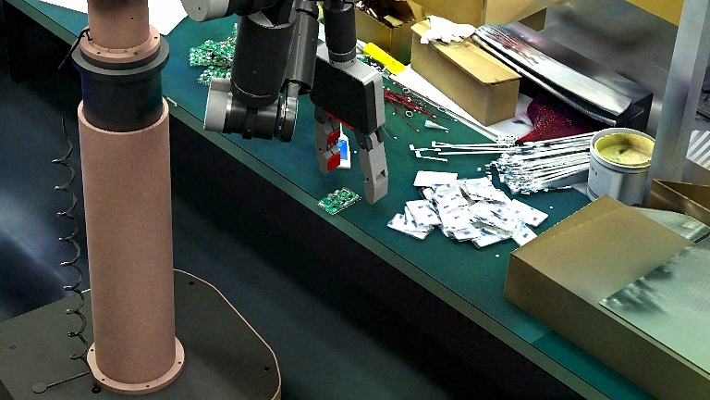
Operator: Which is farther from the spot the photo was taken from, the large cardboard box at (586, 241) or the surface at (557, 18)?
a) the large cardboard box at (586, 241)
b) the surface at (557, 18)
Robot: b
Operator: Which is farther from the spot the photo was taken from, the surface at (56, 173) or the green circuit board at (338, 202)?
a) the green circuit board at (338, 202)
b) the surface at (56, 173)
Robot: b
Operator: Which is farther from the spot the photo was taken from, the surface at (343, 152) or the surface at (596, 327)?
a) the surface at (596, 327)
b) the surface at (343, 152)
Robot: b
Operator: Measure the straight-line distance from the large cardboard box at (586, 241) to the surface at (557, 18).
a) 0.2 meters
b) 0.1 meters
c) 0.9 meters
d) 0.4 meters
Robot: c
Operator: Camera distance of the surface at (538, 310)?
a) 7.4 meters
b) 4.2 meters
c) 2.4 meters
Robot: c
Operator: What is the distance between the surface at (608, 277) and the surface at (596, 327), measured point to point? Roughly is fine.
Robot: 0.1 meters
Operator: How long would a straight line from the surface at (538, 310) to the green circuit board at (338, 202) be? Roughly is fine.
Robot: 0.4 meters
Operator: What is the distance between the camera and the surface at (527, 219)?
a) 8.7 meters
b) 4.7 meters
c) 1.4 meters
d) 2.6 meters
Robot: d
